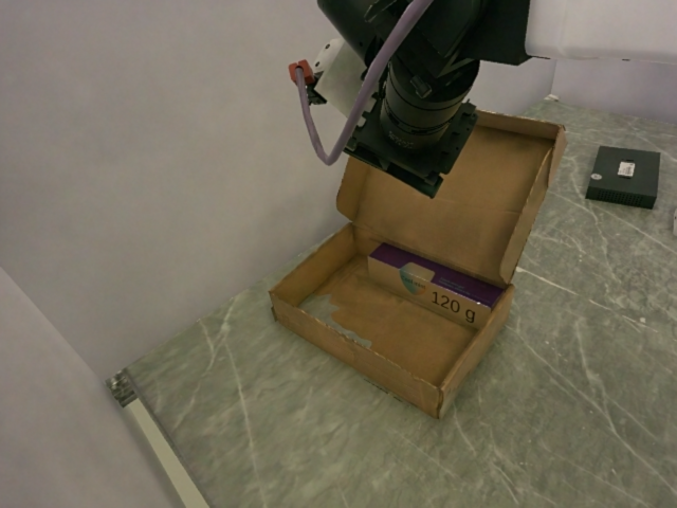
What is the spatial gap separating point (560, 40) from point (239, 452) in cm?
47.4

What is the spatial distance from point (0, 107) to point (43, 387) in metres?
0.300

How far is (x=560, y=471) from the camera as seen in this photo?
0.428 m

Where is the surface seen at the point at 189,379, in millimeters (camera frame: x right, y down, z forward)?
(-193, 163, 565)

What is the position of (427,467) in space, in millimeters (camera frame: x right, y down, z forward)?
(91, 218, 446)

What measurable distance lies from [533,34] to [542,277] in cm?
48.6

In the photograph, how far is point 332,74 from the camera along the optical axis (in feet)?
1.242

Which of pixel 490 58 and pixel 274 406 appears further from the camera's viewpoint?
pixel 274 406

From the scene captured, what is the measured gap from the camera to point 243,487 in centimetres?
45.2

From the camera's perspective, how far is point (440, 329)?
0.578 meters

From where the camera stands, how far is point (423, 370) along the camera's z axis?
53.3 centimetres

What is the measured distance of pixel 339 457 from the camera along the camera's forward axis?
46.4 centimetres

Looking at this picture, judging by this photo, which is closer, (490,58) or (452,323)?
(490,58)

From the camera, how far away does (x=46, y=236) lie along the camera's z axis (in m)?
0.489

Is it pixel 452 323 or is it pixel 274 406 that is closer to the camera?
pixel 274 406

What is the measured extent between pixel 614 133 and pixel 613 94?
189mm

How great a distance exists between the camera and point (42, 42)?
0.415 metres
